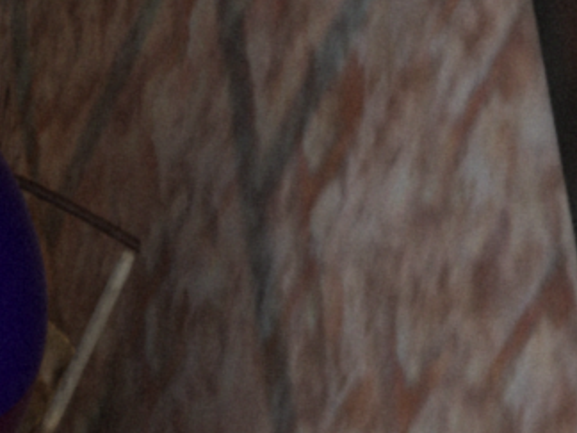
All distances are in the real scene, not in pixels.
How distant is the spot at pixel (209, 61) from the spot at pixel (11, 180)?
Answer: Measured in 3D, the distance from the spot at pixel (11, 180) to the spot at pixel (209, 61) is 0.4 ft.
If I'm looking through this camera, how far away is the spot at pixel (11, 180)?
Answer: Looking through the camera, the spot at pixel (11, 180) is about 4.0 ft away.
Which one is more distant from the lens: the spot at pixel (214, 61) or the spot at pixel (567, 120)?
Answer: Depth comparison of the spot at pixel (214, 61) and the spot at pixel (567, 120): the farther is the spot at pixel (214, 61).
